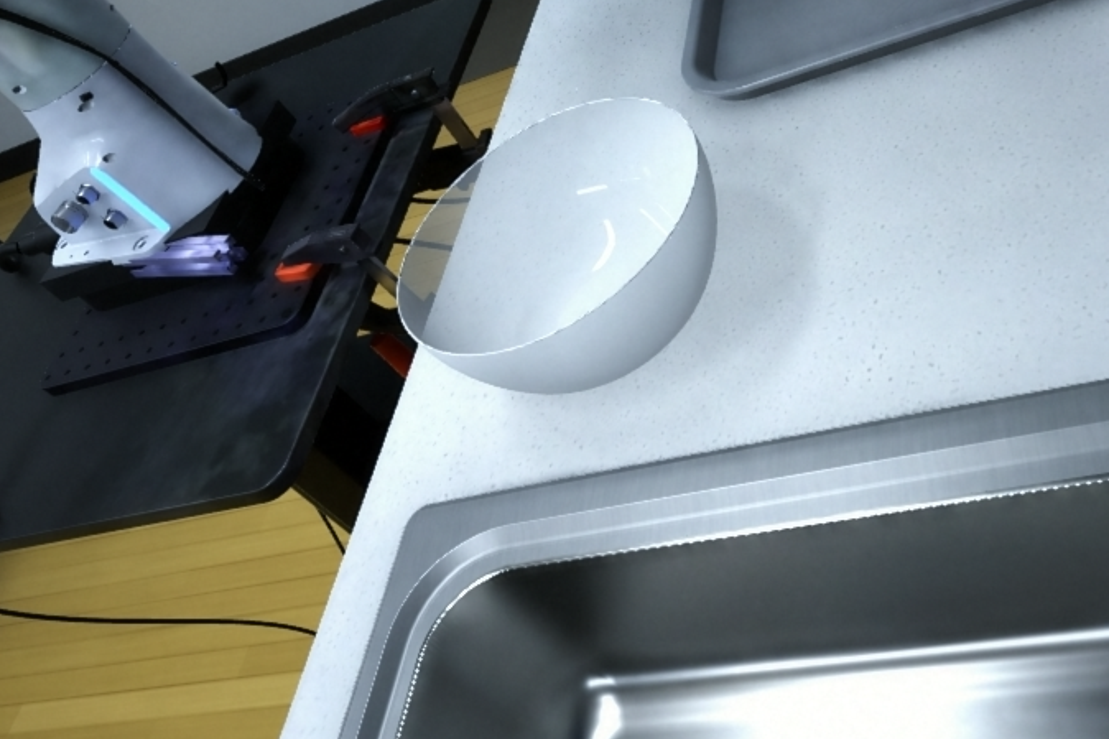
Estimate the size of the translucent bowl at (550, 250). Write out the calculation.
True size ≈ 20.0 cm
Opposite edges: (455, 370), (694, 131)
Size in pixels = √((694 − 455)² + (370 − 131)²) = 338 px
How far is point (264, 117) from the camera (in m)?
1.040
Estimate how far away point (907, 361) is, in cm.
58.3
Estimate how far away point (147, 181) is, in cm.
94.1
